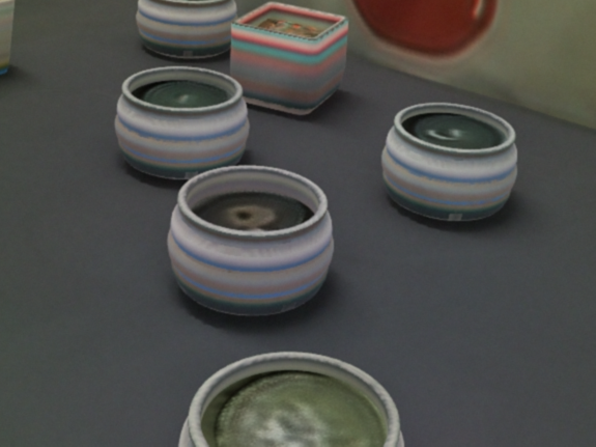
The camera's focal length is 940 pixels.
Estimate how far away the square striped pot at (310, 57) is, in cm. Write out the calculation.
True span ≈ 6.7 cm
Edges: (231, 47), (343, 69)
Span in the image = √((343 - 231)² + (69 - 47)²) = 114 px
Depth = focal length × true span / span in the image = 940 × 6.7 / 114 = 55.2 cm
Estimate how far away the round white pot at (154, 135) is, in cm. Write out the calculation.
True span ≈ 6.3 cm
Edges: (115, 122), (248, 122)
Span in the image = 248 - 115 = 133 px
Depth = focal length × true span / span in the image = 940 × 6.3 / 133 = 44.5 cm
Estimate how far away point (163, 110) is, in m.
0.428
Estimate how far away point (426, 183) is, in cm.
42.3
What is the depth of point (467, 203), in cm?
42.6
